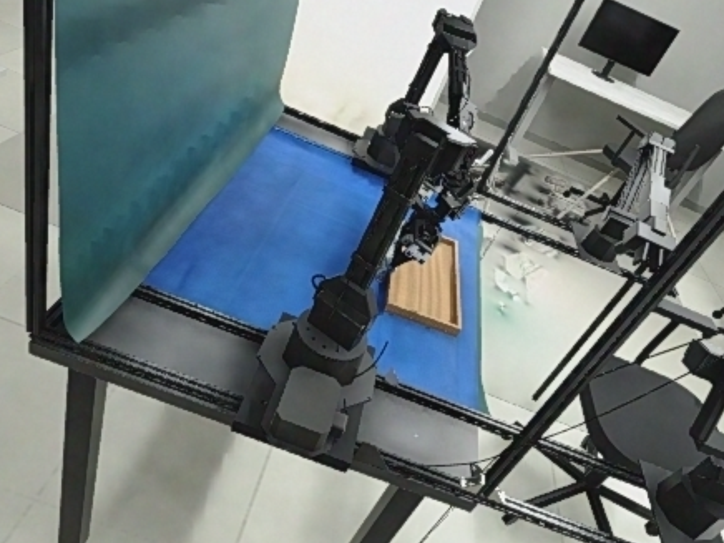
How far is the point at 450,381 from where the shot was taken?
1.13m

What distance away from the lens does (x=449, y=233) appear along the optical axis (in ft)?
5.30

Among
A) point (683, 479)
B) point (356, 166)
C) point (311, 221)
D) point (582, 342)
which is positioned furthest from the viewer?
point (582, 342)

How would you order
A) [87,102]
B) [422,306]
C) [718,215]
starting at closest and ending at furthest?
1. [718,215]
2. [87,102]
3. [422,306]

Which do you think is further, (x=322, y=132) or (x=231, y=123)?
(x=322, y=132)

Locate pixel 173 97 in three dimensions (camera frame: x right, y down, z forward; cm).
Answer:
(-32.4, -29.8, 101.0)

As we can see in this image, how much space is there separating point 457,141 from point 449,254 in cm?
76.0

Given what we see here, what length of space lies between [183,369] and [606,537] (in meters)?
0.75

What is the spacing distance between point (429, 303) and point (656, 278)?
2.160 feet

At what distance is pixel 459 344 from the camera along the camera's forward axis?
1.23 m

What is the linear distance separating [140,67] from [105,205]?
0.679 feet

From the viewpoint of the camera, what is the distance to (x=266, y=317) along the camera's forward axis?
1.08 m

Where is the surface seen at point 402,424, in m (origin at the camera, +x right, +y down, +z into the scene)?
(0.071, 0.268, 0.997)

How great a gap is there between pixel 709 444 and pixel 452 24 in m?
1.17

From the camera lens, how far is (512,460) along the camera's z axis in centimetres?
85.9

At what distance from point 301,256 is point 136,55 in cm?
56.0

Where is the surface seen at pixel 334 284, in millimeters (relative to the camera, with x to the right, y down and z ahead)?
(-42, 21, 891)

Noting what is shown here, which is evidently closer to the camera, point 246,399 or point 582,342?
point 246,399

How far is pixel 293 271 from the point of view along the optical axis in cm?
122.6

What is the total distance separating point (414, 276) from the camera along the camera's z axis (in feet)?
4.47

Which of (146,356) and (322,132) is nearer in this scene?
(146,356)

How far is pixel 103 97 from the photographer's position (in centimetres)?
76.5

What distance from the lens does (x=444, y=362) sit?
1165 mm
